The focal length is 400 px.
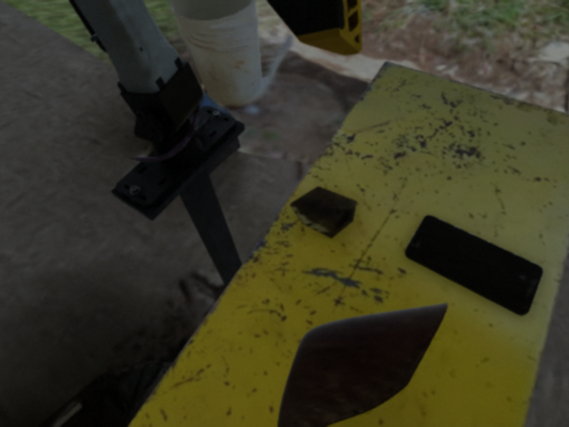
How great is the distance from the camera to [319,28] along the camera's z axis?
0.797 ft

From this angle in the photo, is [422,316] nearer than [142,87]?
Yes

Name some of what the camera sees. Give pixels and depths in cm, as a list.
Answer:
- black phone (503, 268): 47.1 cm
- dark brown block (322, 210): 50.9 cm

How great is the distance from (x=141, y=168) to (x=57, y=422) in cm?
63.3

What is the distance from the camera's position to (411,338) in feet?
0.992

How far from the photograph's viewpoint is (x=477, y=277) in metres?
0.468

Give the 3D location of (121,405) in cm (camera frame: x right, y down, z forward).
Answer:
(-35.0, 41.2, 87.6)

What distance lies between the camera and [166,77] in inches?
18.61

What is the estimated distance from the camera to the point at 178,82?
1.597 ft

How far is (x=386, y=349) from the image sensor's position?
30.3 centimetres

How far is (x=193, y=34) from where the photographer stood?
151.0 centimetres

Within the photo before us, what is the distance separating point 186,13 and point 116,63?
1382mm

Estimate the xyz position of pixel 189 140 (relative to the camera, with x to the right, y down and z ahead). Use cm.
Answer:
(-13.3, -10.3, 57.1)

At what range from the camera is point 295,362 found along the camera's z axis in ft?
1.095

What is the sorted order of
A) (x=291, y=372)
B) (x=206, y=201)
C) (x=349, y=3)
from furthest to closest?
(x=206, y=201)
(x=291, y=372)
(x=349, y=3)

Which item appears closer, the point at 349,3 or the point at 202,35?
the point at 349,3

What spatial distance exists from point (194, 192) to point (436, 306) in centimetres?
43.3

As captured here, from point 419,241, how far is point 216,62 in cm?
134.0
